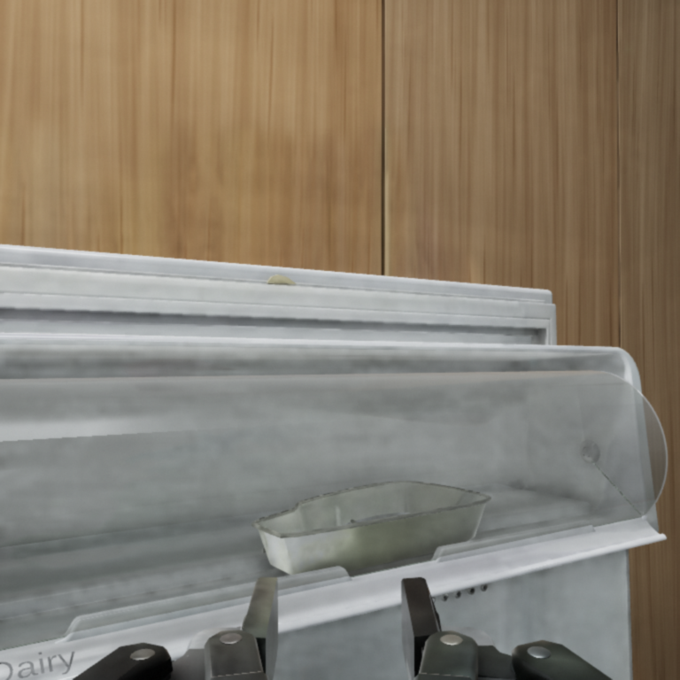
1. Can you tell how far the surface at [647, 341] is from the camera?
86.8 centimetres
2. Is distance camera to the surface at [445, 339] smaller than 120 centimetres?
yes
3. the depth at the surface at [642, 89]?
87.3 centimetres
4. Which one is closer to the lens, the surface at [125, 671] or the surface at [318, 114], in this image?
the surface at [125, 671]
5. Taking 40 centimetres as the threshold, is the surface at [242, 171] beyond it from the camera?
yes
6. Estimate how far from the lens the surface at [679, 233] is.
90.5 centimetres
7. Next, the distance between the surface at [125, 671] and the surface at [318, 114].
56.7 centimetres
